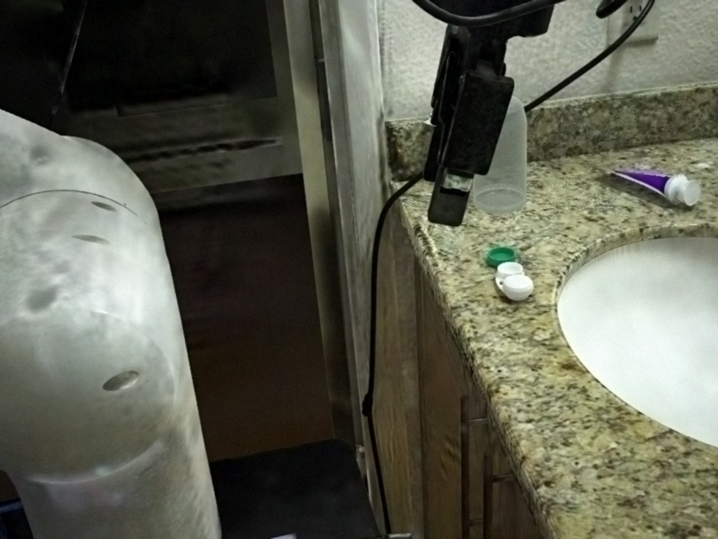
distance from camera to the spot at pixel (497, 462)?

About 988 millimeters from the camera.

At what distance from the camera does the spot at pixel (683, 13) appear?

About 1241 millimeters from the camera.

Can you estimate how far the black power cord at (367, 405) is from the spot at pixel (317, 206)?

About 333 millimeters apart.

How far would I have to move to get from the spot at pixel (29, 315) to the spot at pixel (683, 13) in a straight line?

My estimate is 1081 millimeters.

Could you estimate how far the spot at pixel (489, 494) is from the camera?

It's about 922 millimeters away.

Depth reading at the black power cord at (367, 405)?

1356 millimeters or so.

